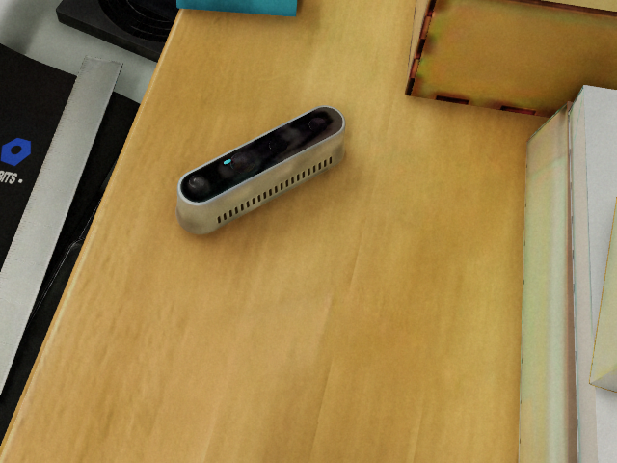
Query: which is nearer, the metal ruler seen at (93, 105) or the book seen at (545, 299)
a. the book b. the metal ruler
Result: a. the book
Query: Along the viewing direction, how far away is point (184, 450)?
a. 37.3 cm b. 24.4 cm
Result: a. 37.3 cm
Query: Is it point (152, 215) or point (3, 13) that's farther from the camera?
a. point (152, 215) b. point (3, 13)
Result: b. point (3, 13)
Query: So how far away from us is point (150, 112) in this picture?
a. 72.6 cm b. 45.2 cm
Result: b. 45.2 cm
